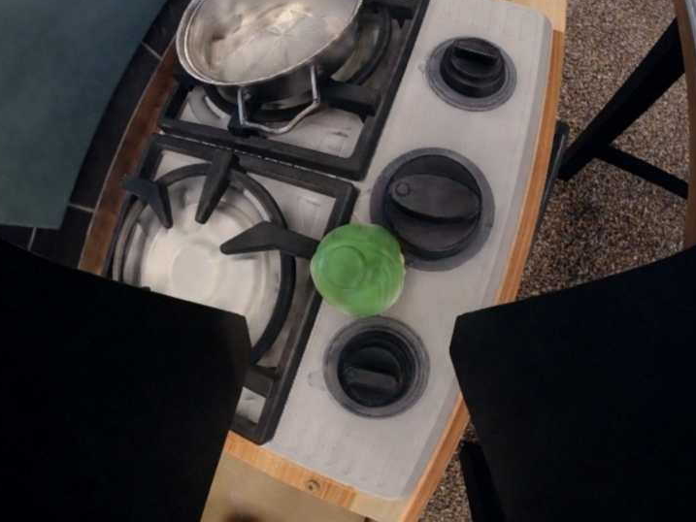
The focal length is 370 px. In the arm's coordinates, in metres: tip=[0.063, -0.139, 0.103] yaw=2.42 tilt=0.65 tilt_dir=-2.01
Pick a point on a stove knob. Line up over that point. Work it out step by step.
Stove knob: at (372, 378)
Spot straight below the gripper: (385, 315)
Error right in the picture ≈ -0.003 m
Error up in the picture ≈ -0.025 m
Picture right, in the arm's axes = (cos(yaw), sin(yaw)) = (cos(2.42), sin(2.42)) = (-0.751, 0.661)
Picture up, in the arm's axes = (-sin(yaw), cos(yaw)) = (-0.661, -0.751)
Move = error right × picture right + error up × picture up = -0.003 × (-0.751, 0.661) + (-0.025) × (-0.661, -0.751) = (0.019, 0.017) m
New position = tip + move = (0.063, -0.139) + (0.019, 0.017) = (0.082, -0.122) m
Length of the move = √(0.019² + 0.017²) = 0.025 m
Already lined up (within 0.02 m)? 0.025 ≥ 0.02, so no
